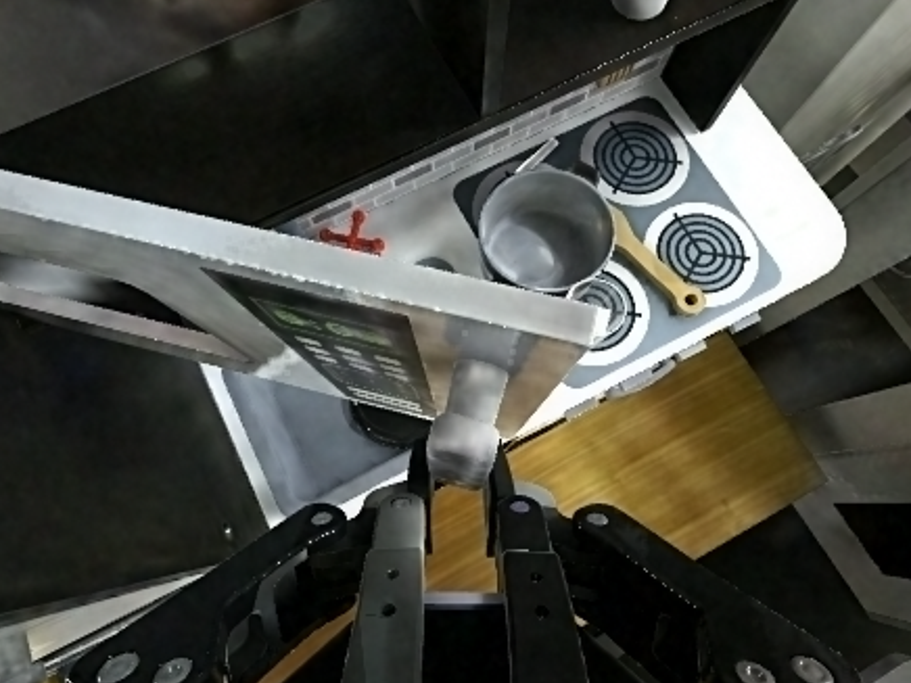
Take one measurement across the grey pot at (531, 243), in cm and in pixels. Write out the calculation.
True size ≈ 12.5 cm
Edges: (479, 229), (616, 229)
Size in pixels = 616 - 479 = 137 px
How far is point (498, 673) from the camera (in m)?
0.078
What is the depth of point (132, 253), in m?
0.105
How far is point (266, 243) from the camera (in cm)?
9.5
